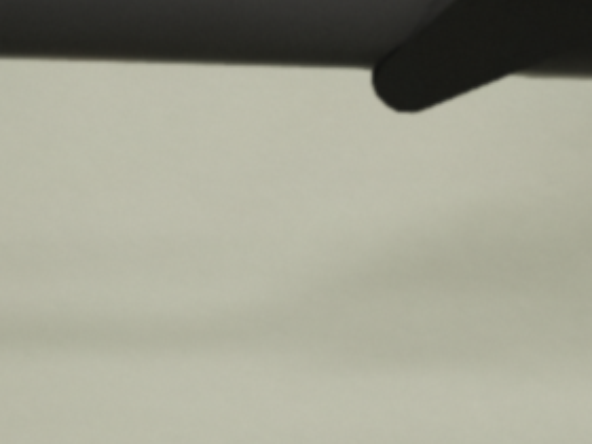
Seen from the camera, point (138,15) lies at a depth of 58 cm.
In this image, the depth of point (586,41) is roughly 59 cm.
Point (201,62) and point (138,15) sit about 1 cm from each other.
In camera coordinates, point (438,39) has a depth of 59 cm.
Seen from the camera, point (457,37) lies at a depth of 59 cm.
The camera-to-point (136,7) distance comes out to 58 cm.
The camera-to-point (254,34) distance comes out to 58 cm.
